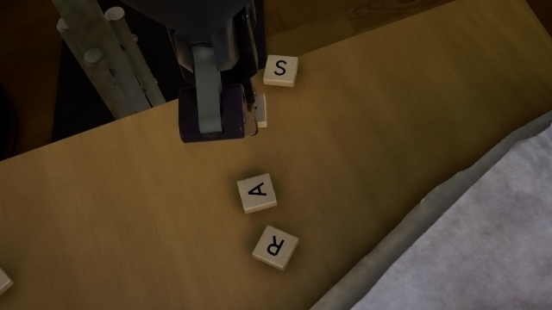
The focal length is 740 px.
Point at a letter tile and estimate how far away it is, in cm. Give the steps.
Pixel: (259, 199)
Edge pixels: (240, 197), (273, 188)
Size in the image = sqrt((273 - 240)^2 + (197 - 188)^2) = 34 px
True size: about 1.9 cm
Distance from the camera = focal length * true size / size in the image = 740 * 1.9 / 34 = 41.4 cm
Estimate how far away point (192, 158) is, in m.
0.436
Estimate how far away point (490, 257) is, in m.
0.353
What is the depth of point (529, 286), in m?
0.345
